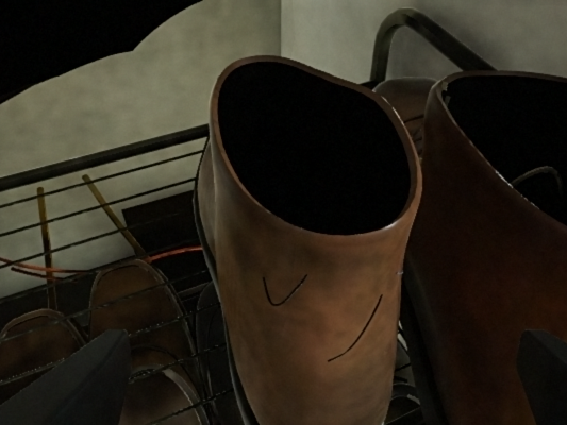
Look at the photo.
is the surface at (165, 356) closer than 200 millimeters to the camera
Answer yes or no. no
Depth reading at the surface at (293, 261)? 165 millimeters
Check whether the brown boot at (336, 160) lies at a greater depth than the surface at (231, 386). Answer yes or no. no
Is the surface at (303, 344) more remote from the camera than the surface at (151, 82)? Answer yes or no. no
Can you tell if the surface at (445, 15) is more than 700 millimeters away from the camera? Answer yes or no. no
Let me check the distance from the brown boot at (336, 160) to the surface at (564, 215). 134 millimeters
